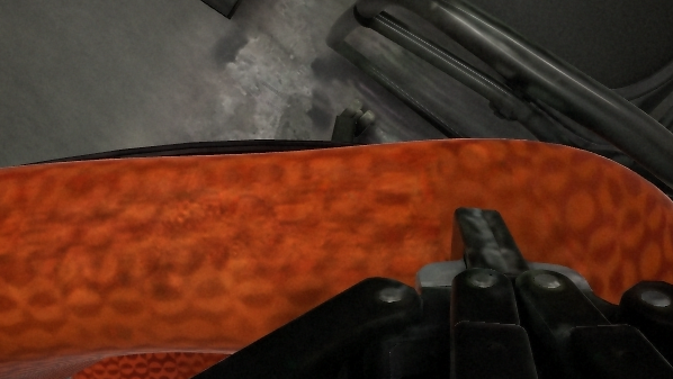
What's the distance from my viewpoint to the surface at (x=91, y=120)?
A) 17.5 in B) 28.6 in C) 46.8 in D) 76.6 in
C)

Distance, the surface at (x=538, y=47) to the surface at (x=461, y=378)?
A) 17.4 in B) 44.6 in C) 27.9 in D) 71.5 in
A)

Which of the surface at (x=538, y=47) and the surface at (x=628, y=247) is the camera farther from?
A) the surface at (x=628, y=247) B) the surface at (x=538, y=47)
B)

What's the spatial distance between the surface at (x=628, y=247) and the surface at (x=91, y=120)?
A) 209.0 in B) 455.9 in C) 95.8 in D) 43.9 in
D)

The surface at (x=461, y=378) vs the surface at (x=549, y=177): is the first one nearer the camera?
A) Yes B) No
A)

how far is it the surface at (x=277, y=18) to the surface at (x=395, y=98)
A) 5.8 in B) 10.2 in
B)

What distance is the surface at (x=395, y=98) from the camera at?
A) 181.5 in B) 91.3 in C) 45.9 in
C)

